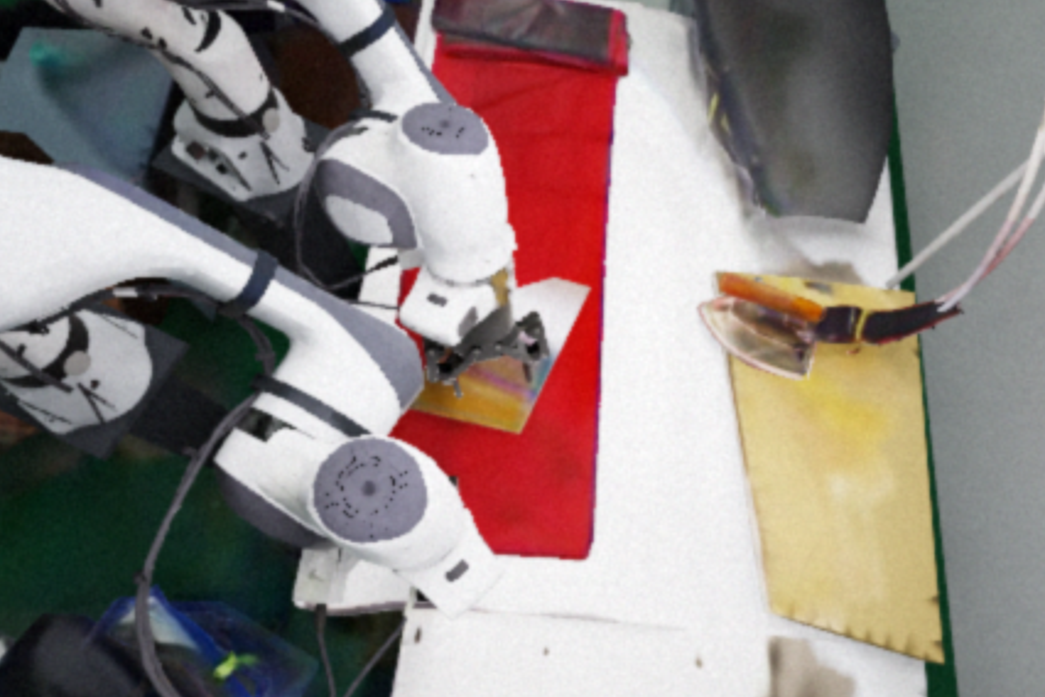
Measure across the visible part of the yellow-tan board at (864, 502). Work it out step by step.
Physical size ~ 27.4 cm
Edges: (748, 512), (929, 497)
Size in pixels = sqrt((929 - 748)**2 + (512 - 497)**2) = 182 px
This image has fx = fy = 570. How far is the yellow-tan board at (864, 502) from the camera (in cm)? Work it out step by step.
Distance = focal length * physical size / size in pixels = 570 * 27.4 / 182 = 85.8 cm
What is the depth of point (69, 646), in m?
1.141
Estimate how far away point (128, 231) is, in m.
0.325
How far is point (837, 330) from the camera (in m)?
0.847
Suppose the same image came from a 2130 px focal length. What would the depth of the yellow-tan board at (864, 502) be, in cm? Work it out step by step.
Distance = focal length * physical size / size in pixels = 2130 * 27.4 / 182 = 320.7 cm
